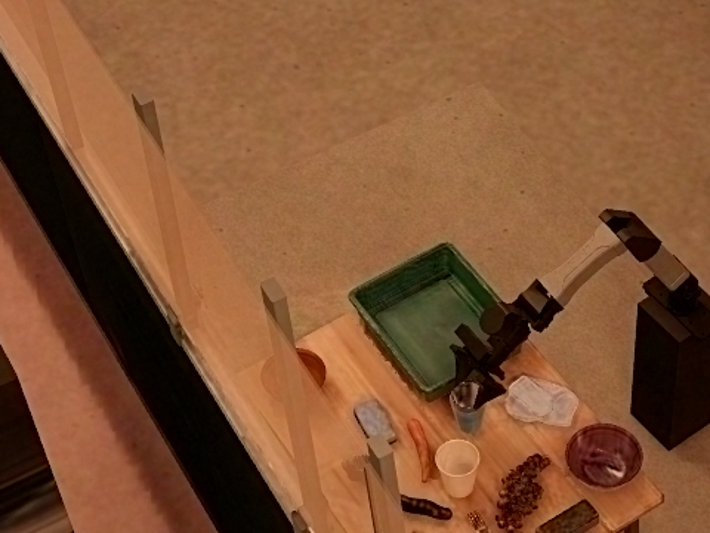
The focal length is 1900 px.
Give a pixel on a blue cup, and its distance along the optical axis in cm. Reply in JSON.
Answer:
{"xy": [465, 424], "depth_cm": 403.0}

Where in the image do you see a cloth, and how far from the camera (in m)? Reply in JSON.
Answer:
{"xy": [530, 399], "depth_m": 4.106}

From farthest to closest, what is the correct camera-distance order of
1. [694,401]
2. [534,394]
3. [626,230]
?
[694,401] > [534,394] > [626,230]

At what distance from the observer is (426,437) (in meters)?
4.07

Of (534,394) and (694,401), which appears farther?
(694,401)

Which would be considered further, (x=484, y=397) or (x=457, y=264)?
(x=457, y=264)

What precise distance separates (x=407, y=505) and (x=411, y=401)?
0.28 meters

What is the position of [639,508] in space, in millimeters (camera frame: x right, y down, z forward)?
(589, 500, 3922)

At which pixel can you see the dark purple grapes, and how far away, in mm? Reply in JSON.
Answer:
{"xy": [522, 475], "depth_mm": 3957}

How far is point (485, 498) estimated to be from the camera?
3966 millimetres

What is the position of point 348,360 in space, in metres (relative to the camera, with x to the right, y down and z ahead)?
(-0.015, 0.208, 4.216)

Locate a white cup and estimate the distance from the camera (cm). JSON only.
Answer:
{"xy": [454, 468], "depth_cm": 398.9}

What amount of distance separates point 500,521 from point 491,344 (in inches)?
14.41

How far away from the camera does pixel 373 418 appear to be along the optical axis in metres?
4.08

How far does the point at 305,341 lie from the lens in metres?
4.26

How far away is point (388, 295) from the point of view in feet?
14.14

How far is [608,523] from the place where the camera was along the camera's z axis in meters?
3.91

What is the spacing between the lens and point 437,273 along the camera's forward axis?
4346 mm

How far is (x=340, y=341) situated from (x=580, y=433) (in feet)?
1.97

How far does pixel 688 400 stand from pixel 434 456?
714mm

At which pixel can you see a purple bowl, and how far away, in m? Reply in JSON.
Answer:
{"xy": [592, 456], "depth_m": 4.004}

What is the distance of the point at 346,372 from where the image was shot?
4.20 m

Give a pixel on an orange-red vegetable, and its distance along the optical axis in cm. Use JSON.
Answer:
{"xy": [417, 433], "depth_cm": 404.9}
